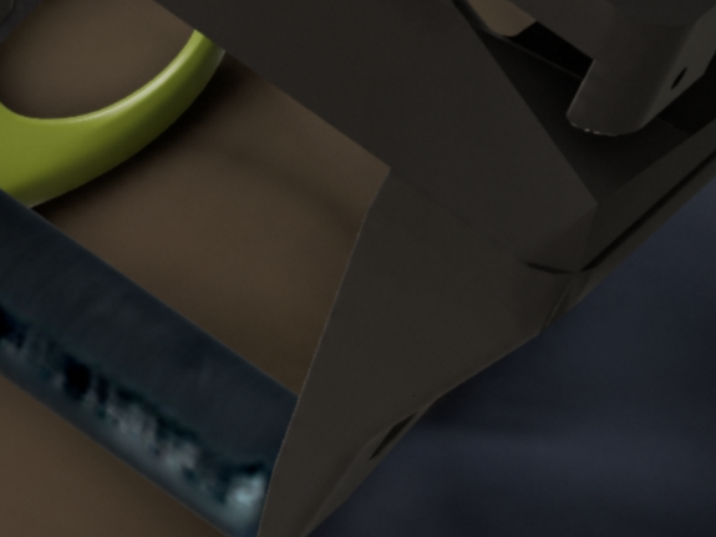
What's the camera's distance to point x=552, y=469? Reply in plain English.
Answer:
In camera coordinates, point x=552, y=469 has a depth of 0.452 m.
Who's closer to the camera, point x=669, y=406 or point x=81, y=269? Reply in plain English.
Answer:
Of point x=669, y=406 and point x=81, y=269, the shallower in depth is point x=81, y=269.
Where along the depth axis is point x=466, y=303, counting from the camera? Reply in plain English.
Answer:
Point x=466, y=303 sits 0.330 m from the camera.
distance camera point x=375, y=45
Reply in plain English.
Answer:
The depth of point x=375, y=45 is 0.325 m.
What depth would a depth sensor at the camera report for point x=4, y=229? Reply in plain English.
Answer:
In camera coordinates, point x=4, y=229 has a depth of 0.404 m.
